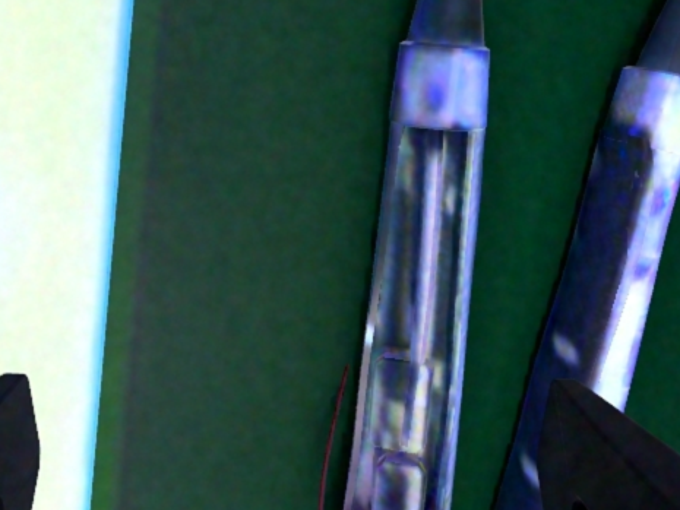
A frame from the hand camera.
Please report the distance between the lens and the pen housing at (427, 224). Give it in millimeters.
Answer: 222 millimeters
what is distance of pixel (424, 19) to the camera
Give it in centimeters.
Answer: 20.9 centimeters
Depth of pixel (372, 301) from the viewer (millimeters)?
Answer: 228 millimeters
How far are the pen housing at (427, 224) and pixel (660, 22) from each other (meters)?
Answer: 0.074 meters
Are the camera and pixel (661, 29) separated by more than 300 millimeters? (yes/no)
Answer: No
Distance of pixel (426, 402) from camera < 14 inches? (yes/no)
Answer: Yes
